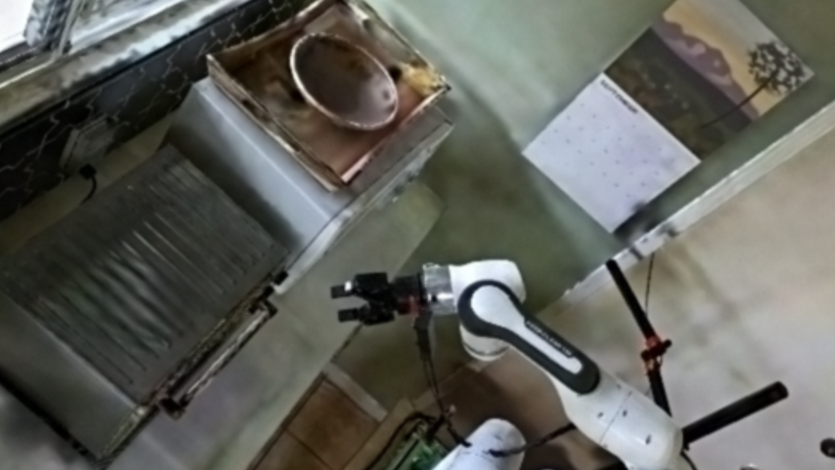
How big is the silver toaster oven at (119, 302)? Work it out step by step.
Physical size ≈ 48.5 cm
Opposite edges: (25, 406), (222, 191)
Size in the image = √((222 - 25)² + (406 - 191)²) = 292 px
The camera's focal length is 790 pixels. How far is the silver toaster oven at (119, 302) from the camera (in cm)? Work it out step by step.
Depth = focal length × physical size / size in the image = 790 × 48.5 / 292 = 131.2 cm
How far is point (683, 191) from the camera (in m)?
1.866
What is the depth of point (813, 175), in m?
1.708
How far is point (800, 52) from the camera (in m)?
1.600
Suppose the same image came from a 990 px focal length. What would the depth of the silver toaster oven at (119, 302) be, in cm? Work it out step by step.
Depth = focal length × physical size / size in the image = 990 × 48.5 / 292 = 164.4 cm
